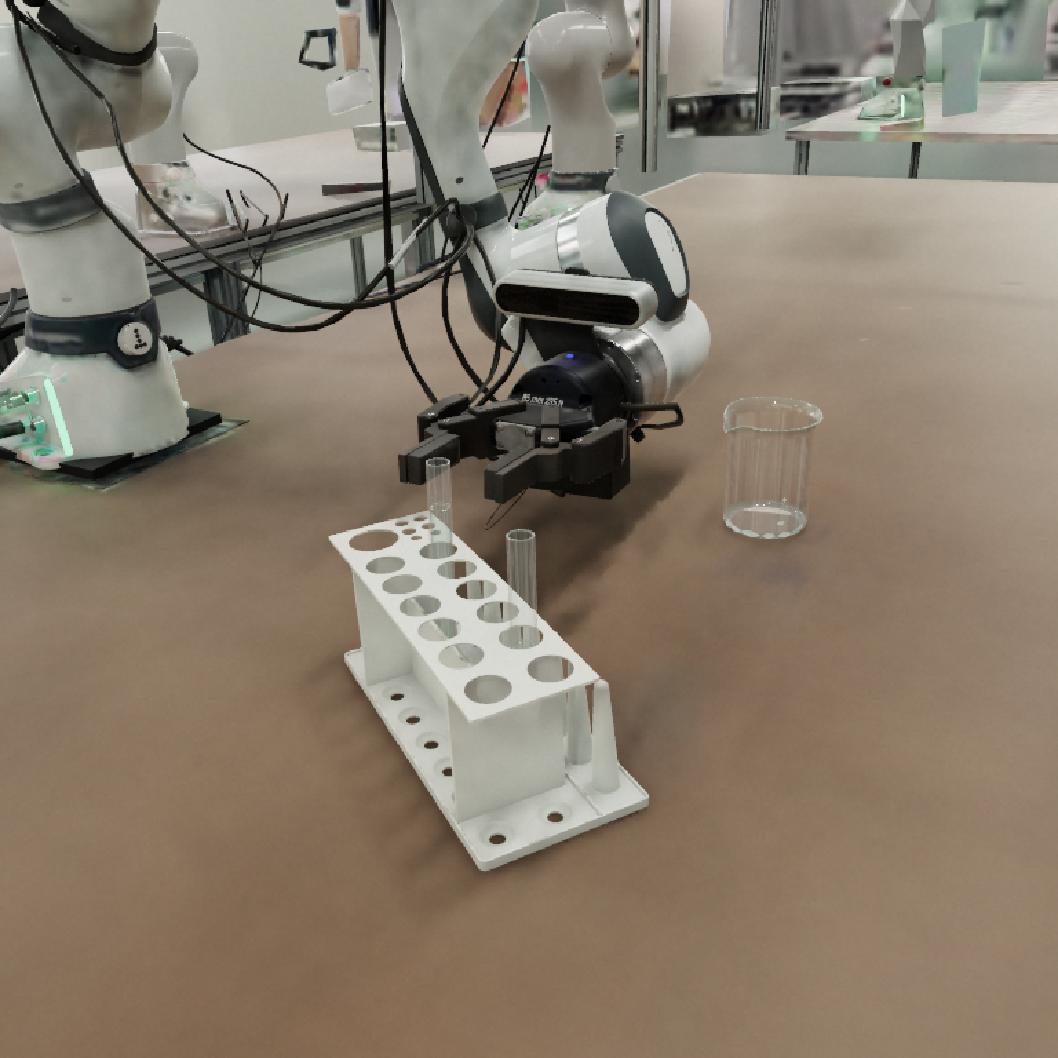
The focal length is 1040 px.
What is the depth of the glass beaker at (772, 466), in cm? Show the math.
True span ≈ 11.9 cm
Endpoints: (772, 396), (772, 538)
Span in pixels = 538 − 396 = 142 px
Depth = focal length × true span ÷ span in pixels = 1040 × 11.9 ÷ 142 = 87.2 cm
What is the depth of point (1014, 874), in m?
0.513
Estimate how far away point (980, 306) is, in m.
1.453
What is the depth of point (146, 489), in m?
0.984
